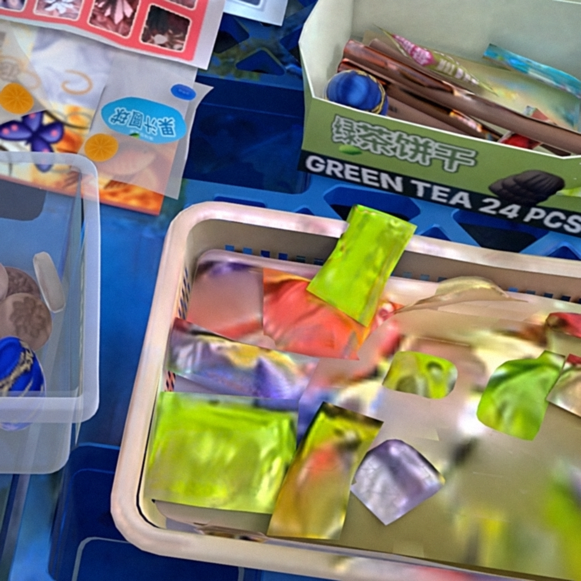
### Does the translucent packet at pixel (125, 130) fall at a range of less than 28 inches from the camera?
No.

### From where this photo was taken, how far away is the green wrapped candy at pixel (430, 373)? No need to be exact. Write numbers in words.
Forty-five inches.

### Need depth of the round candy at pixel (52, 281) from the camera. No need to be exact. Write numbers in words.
Forty-seven inches.

